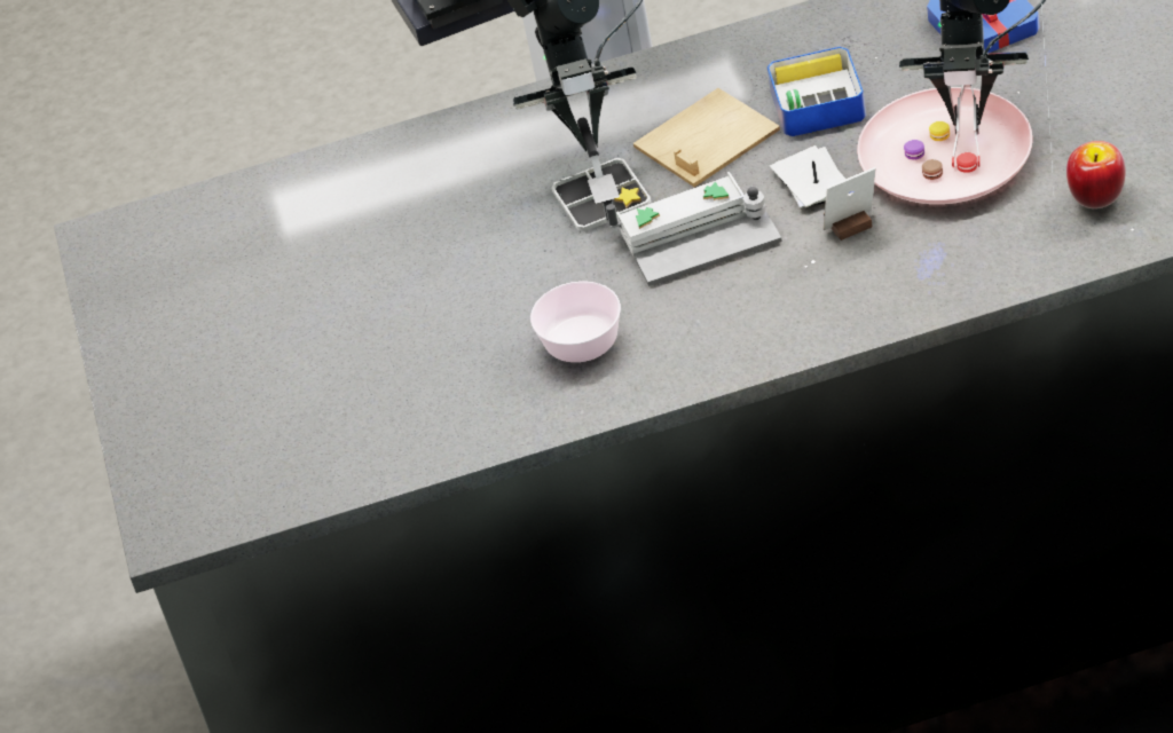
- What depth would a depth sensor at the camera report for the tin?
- approx. 4.14 meters
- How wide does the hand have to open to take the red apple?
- approx. 0.08 meters
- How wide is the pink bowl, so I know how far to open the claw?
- approx. 0.12 meters
